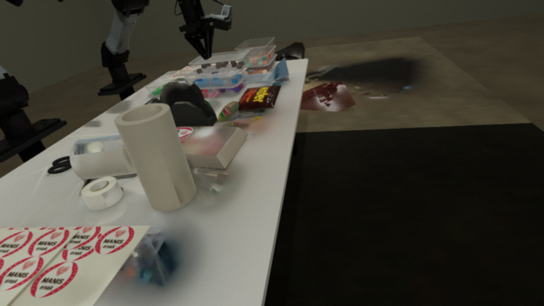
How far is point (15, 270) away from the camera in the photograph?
0.39 m

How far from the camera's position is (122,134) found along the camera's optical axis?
40.4 cm

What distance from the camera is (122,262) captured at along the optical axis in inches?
15.14

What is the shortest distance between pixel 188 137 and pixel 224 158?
0.355ft

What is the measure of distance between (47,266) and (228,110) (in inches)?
17.90

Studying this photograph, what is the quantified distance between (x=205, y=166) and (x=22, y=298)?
0.30m

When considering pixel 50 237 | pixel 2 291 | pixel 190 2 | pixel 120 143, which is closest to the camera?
pixel 2 291

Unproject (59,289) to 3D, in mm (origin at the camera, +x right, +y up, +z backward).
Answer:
(-256, -165, -360)

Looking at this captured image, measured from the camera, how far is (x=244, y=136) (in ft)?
2.10

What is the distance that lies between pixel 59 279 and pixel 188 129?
0.36 m

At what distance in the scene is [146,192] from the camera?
1.494 feet

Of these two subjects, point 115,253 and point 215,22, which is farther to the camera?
point 215,22

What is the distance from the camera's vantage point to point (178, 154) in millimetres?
443

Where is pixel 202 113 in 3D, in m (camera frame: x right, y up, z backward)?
(-0.160, 0.092, -0.693)

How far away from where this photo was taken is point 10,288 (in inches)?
14.38

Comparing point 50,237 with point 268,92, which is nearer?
point 50,237

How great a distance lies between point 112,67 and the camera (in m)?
1.12
